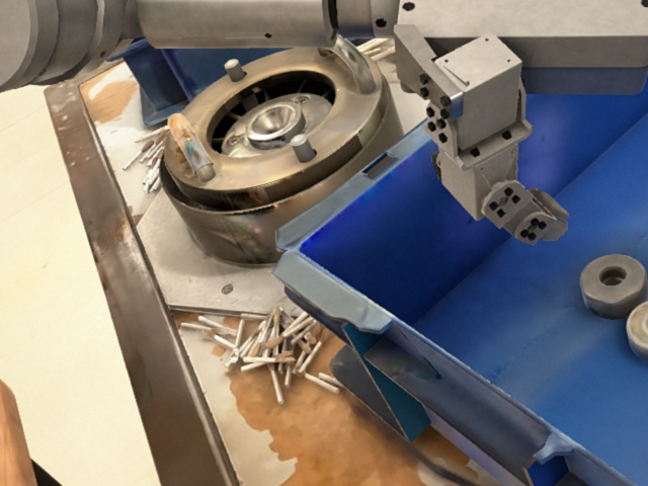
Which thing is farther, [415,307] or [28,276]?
[28,276]

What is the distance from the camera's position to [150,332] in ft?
1.970

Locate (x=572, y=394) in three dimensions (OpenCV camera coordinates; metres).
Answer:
(0.137, 0.083, 0.428)

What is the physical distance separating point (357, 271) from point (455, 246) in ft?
0.257

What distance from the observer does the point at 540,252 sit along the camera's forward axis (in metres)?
0.513

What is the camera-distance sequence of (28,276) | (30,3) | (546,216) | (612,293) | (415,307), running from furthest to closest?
1. (28,276)
2. (415,307)
3. (612,293)
4. (546,216)
5. (30,3)

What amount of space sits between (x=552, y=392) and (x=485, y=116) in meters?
0.197

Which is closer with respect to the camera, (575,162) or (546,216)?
(546,216)

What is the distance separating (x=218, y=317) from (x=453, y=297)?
189 millimetres

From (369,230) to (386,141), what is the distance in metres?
0.164

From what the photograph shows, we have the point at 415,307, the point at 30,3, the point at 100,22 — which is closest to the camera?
the point at 30,3

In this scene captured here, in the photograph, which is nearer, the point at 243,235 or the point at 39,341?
the point at 243,235

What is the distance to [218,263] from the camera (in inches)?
24.97

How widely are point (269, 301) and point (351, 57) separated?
20.2cm

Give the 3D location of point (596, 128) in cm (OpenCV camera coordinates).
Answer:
(19.1, -8.1, 54.5)

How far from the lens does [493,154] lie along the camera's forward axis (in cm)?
31.6

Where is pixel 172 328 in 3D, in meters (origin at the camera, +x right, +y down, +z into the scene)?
(-0.117, 0.066, 0.596)

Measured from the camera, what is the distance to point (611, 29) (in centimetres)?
30.1

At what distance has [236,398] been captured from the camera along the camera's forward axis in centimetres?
53.2

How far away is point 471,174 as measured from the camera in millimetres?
323

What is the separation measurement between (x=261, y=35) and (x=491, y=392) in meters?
0.188

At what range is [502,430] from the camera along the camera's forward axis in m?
0.330

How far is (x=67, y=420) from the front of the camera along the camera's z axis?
1.698 m
